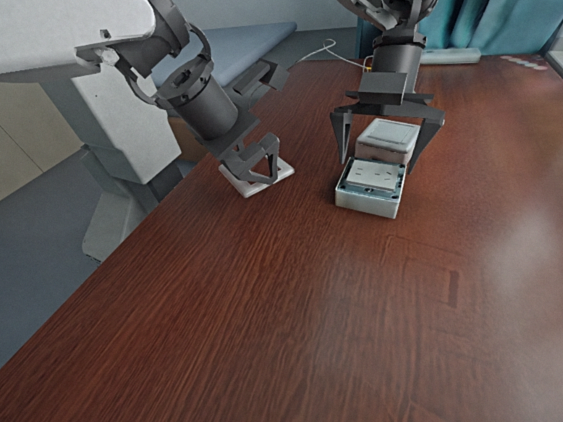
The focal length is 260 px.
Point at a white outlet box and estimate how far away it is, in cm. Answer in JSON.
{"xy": [370, 184], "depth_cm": 36.5}
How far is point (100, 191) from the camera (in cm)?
182.8
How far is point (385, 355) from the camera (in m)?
0.248
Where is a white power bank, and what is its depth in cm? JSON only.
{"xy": [451, 53], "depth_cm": 72.5}
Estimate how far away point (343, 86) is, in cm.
73.2
